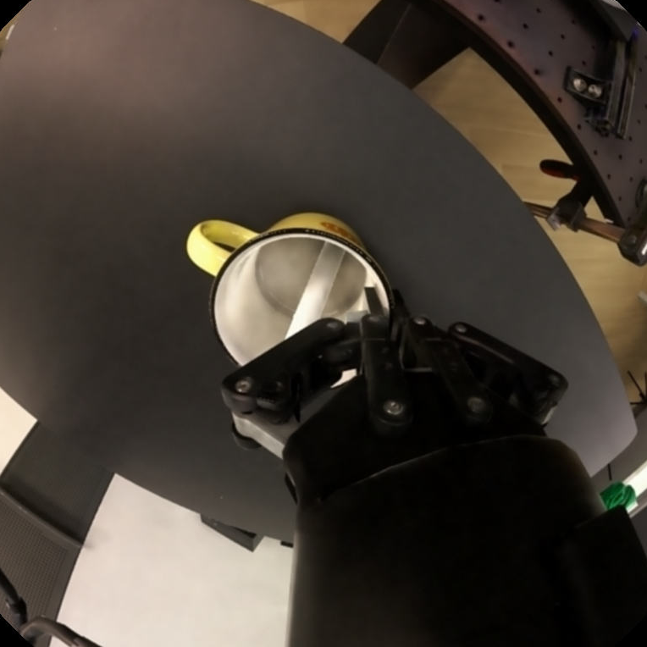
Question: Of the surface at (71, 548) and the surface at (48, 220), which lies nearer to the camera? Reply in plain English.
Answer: The surface at (48, 220) is in front.

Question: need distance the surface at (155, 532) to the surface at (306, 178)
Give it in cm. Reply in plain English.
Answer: About 100.9 cm, straight-line.

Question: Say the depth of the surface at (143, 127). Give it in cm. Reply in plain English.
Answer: Around 16.6 cm.

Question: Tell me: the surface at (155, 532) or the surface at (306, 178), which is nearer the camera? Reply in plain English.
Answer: The surface at (306, 178).

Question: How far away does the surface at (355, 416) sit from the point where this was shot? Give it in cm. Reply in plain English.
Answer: Approximately 8.2 cm.

